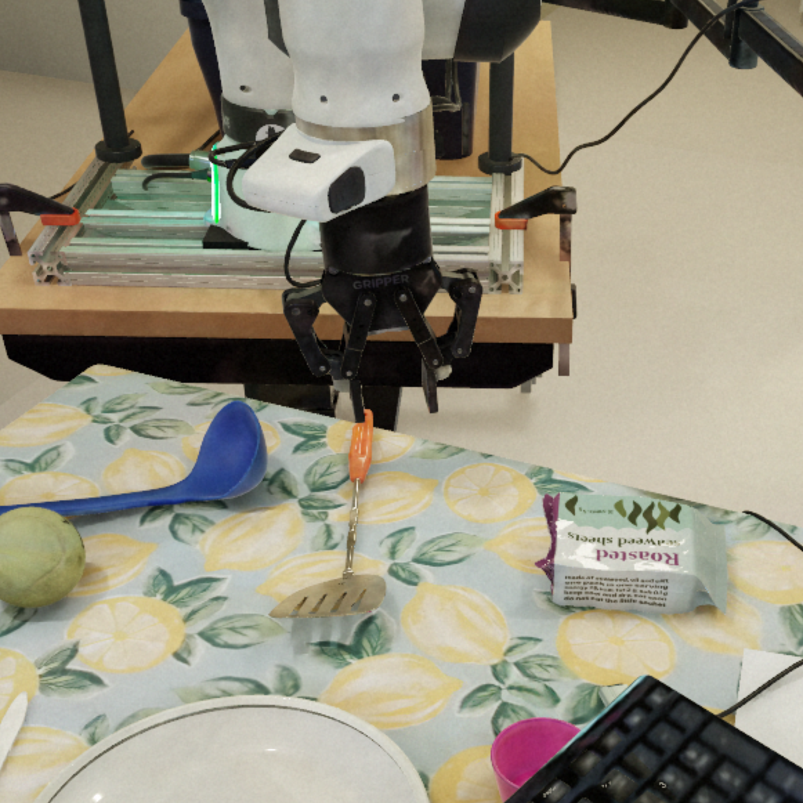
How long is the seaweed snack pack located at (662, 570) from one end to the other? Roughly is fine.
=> Approx. 5 inches
